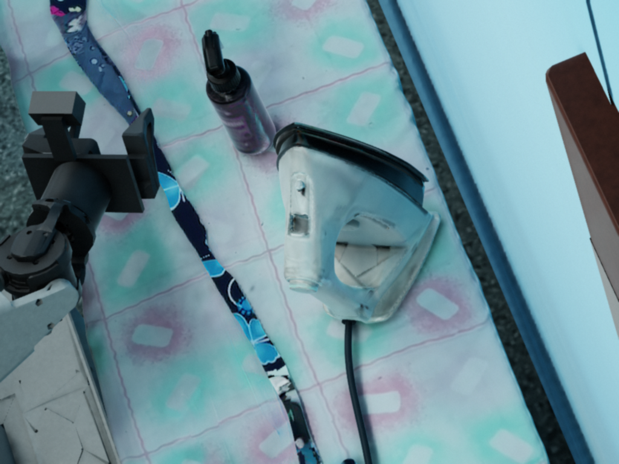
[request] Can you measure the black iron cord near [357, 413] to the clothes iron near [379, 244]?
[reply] Approximately 0.16 meters.
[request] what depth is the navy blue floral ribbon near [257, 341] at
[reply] Approximately 2.10 meters.
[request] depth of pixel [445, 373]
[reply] Approximately 2.05 meters.
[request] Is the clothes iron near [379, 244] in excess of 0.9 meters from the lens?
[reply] Yes.
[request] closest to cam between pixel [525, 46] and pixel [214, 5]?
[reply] Pixel [525, 46].
